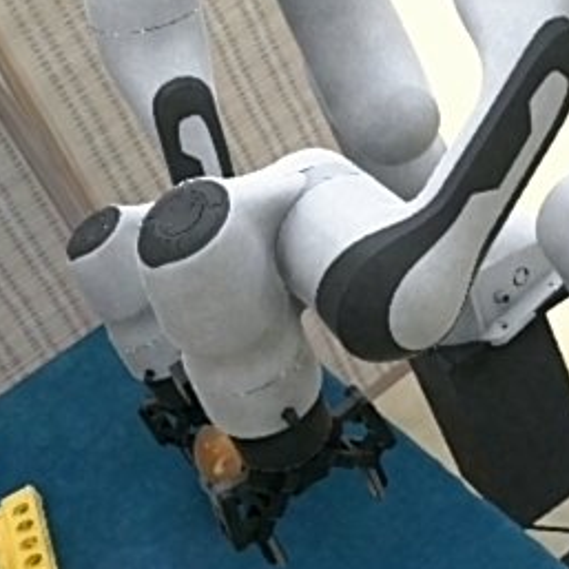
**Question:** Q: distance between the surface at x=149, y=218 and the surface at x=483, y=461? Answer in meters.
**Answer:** 0.96

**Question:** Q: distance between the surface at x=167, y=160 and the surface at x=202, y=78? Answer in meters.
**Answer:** 0.09

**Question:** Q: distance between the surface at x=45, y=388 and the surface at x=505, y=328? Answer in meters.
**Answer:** 0.64

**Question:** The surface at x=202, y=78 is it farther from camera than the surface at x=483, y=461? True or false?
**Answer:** False.

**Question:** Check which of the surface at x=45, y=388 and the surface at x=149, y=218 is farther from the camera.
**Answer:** surface at x=45, y=388

